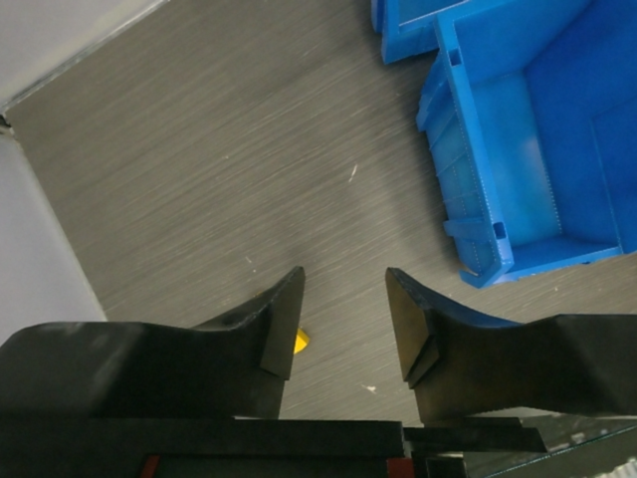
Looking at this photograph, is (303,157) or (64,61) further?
(64,61)

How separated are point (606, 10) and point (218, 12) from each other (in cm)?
41.5

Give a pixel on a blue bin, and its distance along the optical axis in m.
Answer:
(594, 147), 0.180 m

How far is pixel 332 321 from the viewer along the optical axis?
302mm

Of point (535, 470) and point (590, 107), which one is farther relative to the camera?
point (535, 470)

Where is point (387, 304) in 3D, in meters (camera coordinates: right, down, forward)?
(0.098, 0.087, 0.285)

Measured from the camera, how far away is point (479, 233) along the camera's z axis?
0.583ft

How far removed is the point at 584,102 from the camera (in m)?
0.179

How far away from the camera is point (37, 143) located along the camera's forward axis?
0.385 metres

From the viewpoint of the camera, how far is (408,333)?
9.5cm

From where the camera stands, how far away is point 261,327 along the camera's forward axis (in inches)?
3.30

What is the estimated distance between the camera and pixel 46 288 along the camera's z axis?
409mm

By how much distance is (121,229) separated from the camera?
36.3cm

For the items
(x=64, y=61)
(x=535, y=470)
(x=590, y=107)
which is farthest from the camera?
(x=64, y=61)

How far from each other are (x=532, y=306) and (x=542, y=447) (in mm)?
289

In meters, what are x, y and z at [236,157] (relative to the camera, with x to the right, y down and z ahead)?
(-0.106, -0.112, 0.320)

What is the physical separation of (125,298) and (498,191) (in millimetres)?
539

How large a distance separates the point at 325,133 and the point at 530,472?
51.2 cm
